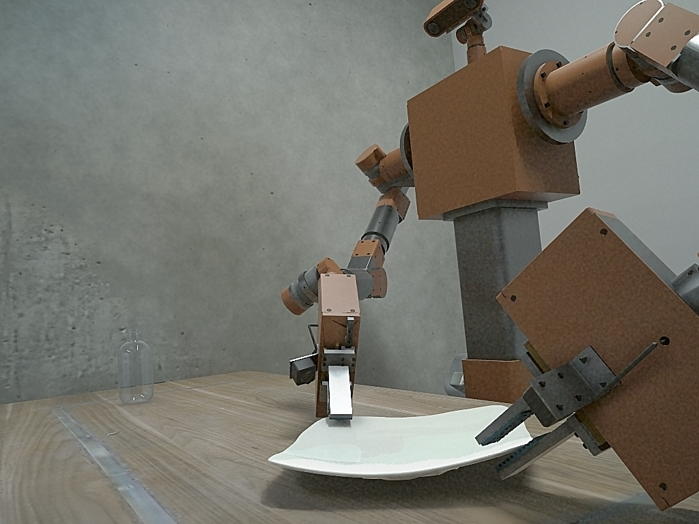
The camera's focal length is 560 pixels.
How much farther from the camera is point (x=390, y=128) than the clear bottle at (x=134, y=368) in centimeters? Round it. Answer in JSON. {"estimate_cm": 85}
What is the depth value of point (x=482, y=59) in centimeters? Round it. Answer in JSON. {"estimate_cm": 101}
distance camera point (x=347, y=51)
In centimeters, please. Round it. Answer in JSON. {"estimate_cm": 185}
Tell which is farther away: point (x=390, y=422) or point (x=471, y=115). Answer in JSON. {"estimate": "point (x=471, y=115)"}
